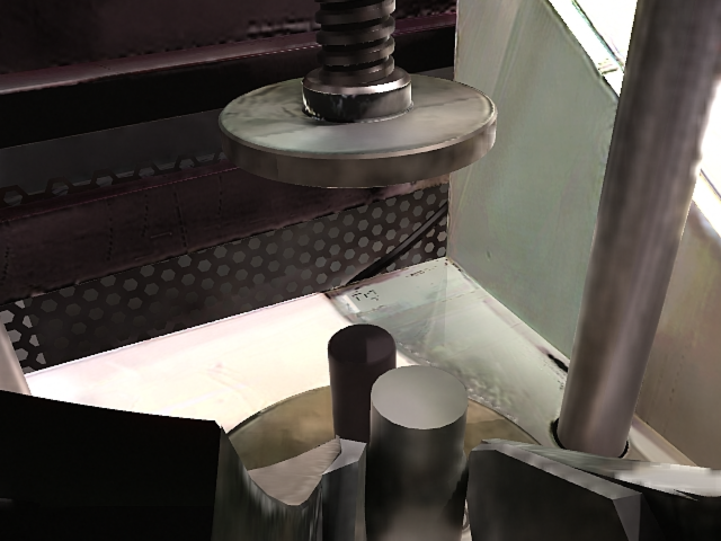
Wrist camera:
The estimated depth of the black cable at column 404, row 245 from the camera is 39 centimeters.
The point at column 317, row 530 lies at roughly 5 centimeters from the camera.
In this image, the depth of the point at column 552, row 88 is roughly 24 centimeters.
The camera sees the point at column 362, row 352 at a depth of 16 centimeters.
